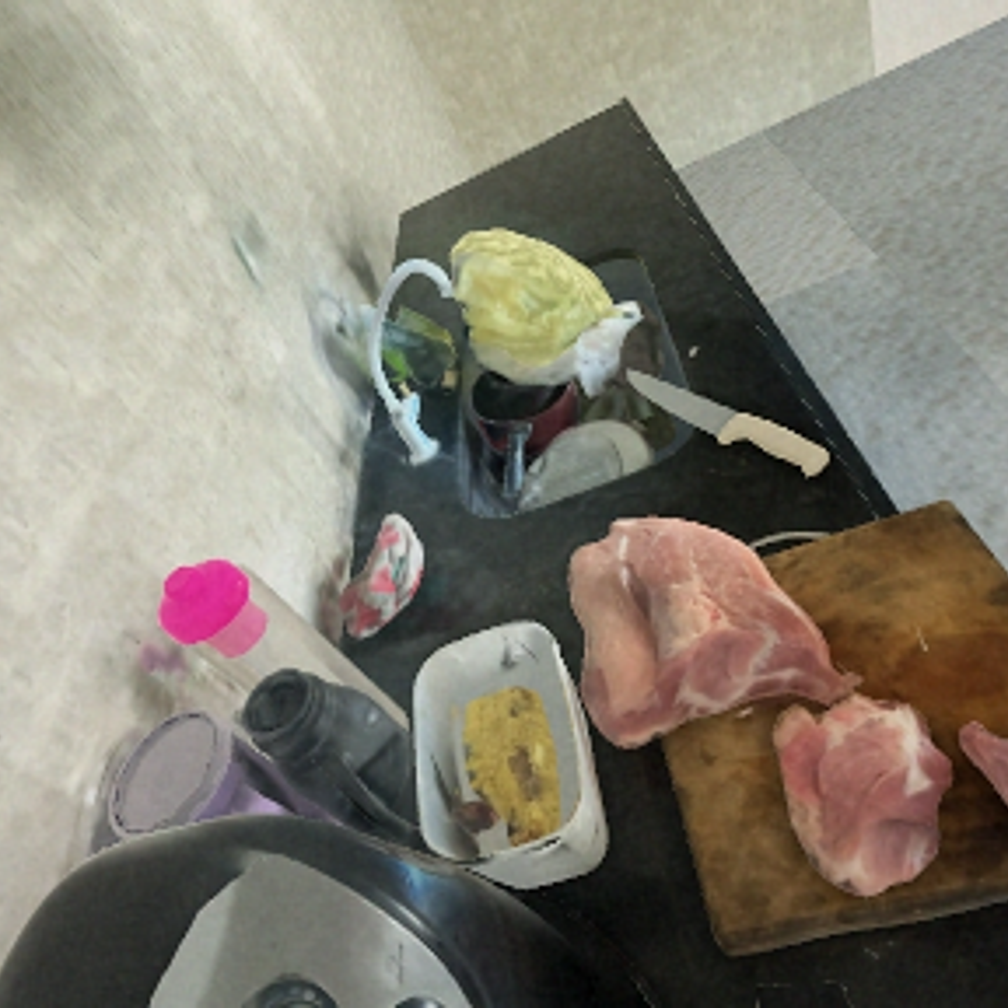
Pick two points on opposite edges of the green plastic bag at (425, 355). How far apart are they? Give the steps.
True size ~ 11.5 cm
Endpoints: (392, 322), (444, 374)
Size in the image = sqrt((444 - 392)**2 + (374 - 322)**2) = 74 px
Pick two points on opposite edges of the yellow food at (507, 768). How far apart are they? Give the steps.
True size ~ 10.5 cm
Endpoints: (507, 690), (507, 822)
Size in the image = 822 - 690 = 132 px
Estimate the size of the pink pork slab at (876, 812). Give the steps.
True size ~ 12.1 cm
Endpoints: (844, 700), (897, 881)
Size in the image = sqrt((897 - 844)**2 + (881 - 700)**2) = 189 px
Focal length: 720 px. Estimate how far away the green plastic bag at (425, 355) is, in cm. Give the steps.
Distance from the camera = focal length * true size / size in the image = 720 * 11.5 / 74 = 111.9 cm
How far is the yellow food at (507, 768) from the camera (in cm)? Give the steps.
Distance from the camera = focal length * true size / size in the image = 720 * 10.5 / 132 = 57.3 cm
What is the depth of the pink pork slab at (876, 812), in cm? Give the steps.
Distance from the camera = focal length * true size / size in the image = 720 * 12.1 / 189 = 46.1 cm
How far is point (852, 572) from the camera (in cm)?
61.6
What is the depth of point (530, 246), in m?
1.11
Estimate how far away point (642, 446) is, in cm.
97.7
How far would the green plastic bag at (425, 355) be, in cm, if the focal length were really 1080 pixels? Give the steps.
Distance from the camera = focal length * true size / size in the image = 1080 * 11.5 / 74 = 167.8 cm
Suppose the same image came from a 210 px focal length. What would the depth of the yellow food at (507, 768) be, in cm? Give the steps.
Distance from the camera = focal length * true size / size in the image = 210 * 10.5 / 132 = 16.7 cm
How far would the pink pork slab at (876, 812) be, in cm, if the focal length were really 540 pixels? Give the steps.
Distance from the camera = focal length * true size / size in the image = 540 * 12.1 / 189 = 34.6 cm
